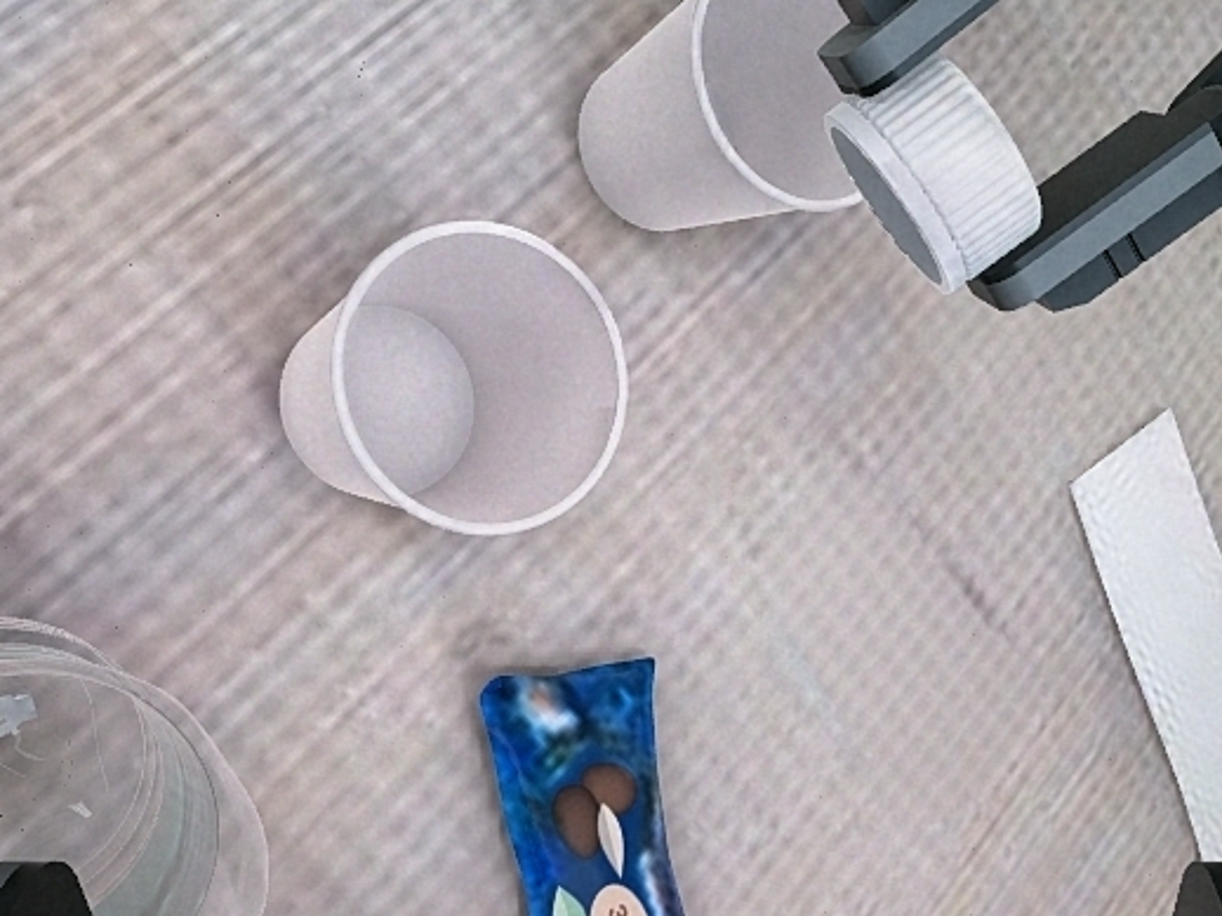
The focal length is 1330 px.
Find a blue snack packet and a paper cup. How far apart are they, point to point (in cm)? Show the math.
Blue snack packet: pixel (594, 830), depth ≈ 37.8 cm
Paper cup: pixel (490, 380), depth ≈ 35.4 cm
Difference in the image plane ≈ 12.8 cm
Depth difference = 37.8 − 35.4 = 2.4 cm
Straight-line distance = √(difference in the image plane² + depth difference²) = √(12.8² + 2.4²) = 13.0 cm
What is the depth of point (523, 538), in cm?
38.3
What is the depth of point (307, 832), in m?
0.352
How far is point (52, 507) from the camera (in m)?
0.317
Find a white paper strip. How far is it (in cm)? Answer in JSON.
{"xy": [1204, 740], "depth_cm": 54.5}
